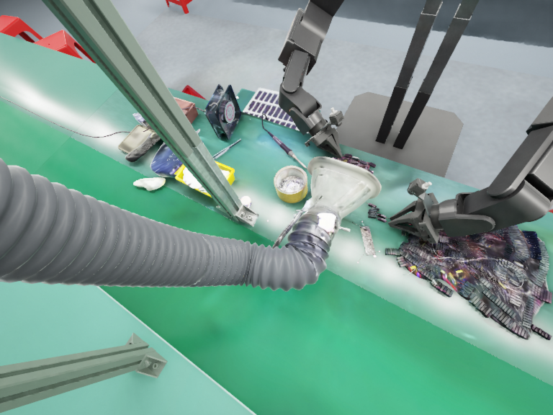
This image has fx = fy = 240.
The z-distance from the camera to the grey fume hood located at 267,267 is 413 mm.
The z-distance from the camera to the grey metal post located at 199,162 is 441 mm.
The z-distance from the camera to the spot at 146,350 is 548 mm.
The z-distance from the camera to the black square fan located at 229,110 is 765 mm.
